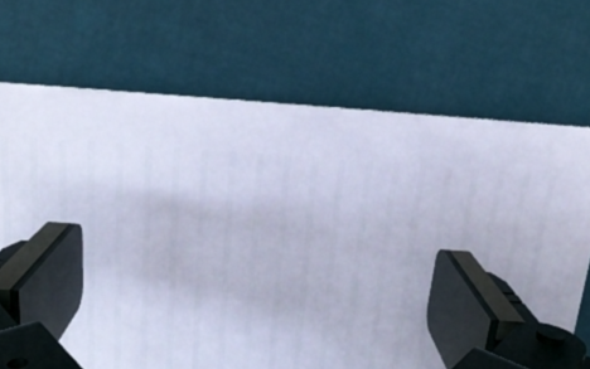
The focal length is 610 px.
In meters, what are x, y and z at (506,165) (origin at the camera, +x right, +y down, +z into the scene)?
(0.063, -0.006, 0.180)

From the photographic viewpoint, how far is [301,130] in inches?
6.86

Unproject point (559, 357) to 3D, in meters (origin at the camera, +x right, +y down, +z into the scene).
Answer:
(0.044, 0.029, 0.100)

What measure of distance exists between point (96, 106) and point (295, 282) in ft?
0.256

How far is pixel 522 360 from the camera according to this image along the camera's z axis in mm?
98

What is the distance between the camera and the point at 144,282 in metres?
0.184

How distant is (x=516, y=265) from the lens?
0.189 m

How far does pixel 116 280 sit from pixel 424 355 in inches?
3.93

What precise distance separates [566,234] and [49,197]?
0.156m

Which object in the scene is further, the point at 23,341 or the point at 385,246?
the point at 385,246

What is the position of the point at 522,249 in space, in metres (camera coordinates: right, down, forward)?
(0.071, 0.020, 0.188)

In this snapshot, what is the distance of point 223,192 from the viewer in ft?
0.585

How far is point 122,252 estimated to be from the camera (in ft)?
0.595

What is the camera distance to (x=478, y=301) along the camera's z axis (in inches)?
4.69

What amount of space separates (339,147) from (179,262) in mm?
59

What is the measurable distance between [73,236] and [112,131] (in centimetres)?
4.4

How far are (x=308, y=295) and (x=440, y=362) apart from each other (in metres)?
0.050

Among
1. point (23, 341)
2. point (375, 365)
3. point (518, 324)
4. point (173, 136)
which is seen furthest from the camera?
point (375, 365)

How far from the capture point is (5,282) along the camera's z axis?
0.359 feet

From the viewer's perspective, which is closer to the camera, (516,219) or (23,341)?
(23,341)

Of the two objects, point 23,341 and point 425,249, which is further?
point 425,249

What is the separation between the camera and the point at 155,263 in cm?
18.3

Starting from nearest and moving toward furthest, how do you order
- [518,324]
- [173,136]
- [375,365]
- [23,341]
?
[23,341]
[518,324]
[173,136]
[375,365]
